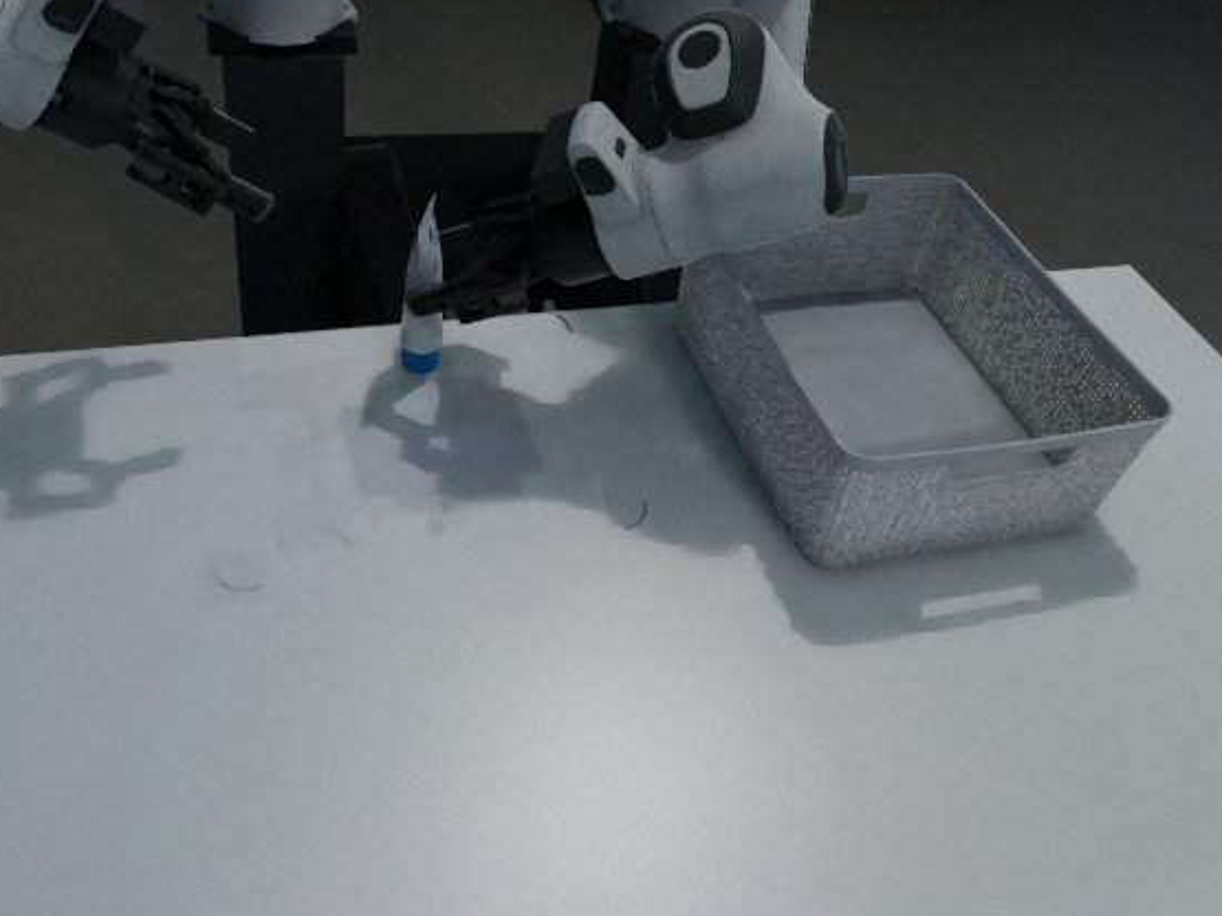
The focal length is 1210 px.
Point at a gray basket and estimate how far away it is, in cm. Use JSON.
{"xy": [897, 401], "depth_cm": 106.3}
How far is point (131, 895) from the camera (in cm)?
67.5
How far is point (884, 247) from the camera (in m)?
1.159
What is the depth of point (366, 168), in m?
1.589
